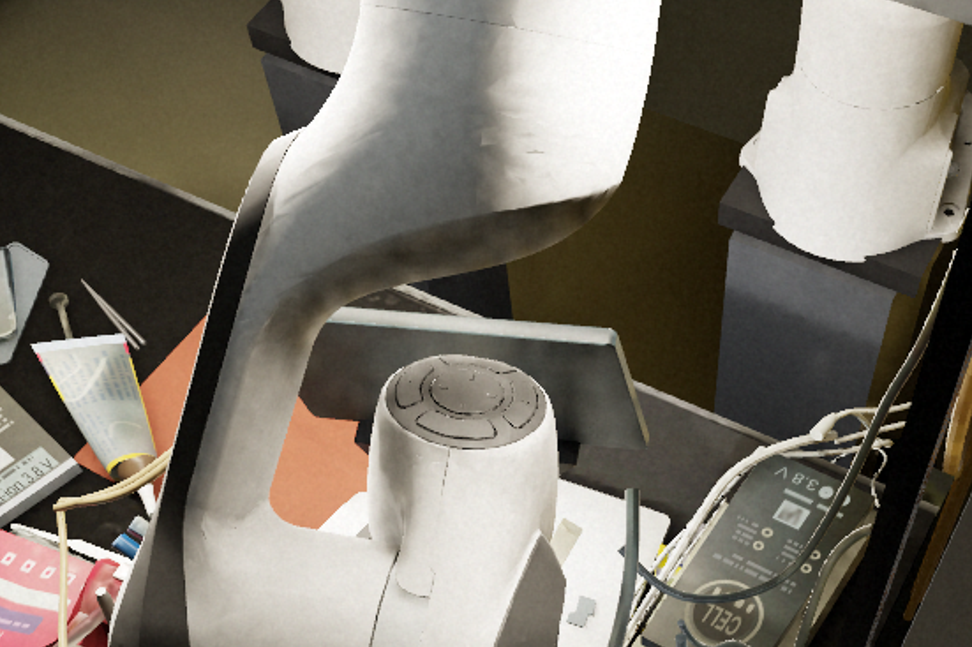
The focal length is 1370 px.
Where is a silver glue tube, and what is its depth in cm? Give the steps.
Pixel: (119, 418)
Edges: (72, 416), (137, 379)
Span in pixels = √((137 − 72)² + (416 − 379)²) = 75 px
Physical span ≈ 5.7 cm
Depth = focal length × physical span ÷ span in pixels = 1370 × 5.7 ÷ 75 = 104.1 cm
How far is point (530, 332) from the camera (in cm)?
64.4
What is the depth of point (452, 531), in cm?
55.5
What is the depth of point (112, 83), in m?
2.289
